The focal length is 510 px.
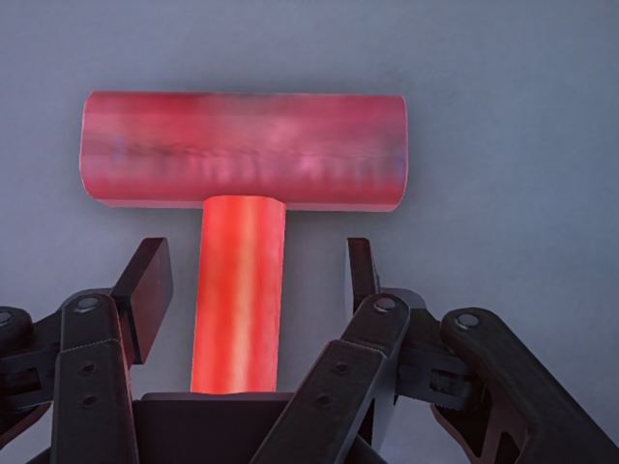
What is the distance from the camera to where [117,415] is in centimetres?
8.3

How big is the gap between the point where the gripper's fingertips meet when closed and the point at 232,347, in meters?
0.031

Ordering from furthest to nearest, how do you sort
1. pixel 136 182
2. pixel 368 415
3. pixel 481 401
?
pixel 136 182 > pixel 481 401 > pixel 368 415

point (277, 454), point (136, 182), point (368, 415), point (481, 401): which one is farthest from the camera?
point (136, 182)

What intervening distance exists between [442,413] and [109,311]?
8.0 centimetres

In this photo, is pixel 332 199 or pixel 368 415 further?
pixel 332 199

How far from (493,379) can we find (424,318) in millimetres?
28

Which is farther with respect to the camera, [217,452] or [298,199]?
[298,199]

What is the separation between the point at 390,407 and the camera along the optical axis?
0.378 ft

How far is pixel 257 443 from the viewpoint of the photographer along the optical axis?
0.086m

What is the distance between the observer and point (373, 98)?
0.162 meters

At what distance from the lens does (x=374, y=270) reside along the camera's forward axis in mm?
145

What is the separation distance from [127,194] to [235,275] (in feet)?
0.141

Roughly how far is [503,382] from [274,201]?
90 millimetres

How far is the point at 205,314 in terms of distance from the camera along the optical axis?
0.158 m

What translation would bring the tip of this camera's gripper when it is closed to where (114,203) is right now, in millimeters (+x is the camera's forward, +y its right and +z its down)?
(3, -49, -18)

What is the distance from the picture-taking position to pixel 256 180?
0.514 ft

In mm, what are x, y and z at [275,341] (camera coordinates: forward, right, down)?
(162, -11, 35)

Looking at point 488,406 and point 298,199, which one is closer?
point 488,406

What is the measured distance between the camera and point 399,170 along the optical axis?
156 millimetres

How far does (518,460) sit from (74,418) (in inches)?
2.80

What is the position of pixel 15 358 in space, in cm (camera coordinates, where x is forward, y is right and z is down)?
(11.4, -6.5, 2.8)

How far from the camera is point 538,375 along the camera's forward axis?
9.8cm

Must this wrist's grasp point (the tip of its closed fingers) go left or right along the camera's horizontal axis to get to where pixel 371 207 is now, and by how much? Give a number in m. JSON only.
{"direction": "right", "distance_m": 0.038}

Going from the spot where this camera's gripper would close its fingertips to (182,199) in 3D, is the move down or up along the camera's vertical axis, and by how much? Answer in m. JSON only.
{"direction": "up", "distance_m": 0.019}

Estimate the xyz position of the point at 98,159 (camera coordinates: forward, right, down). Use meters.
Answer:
(0.156, -0.064, -0.022)
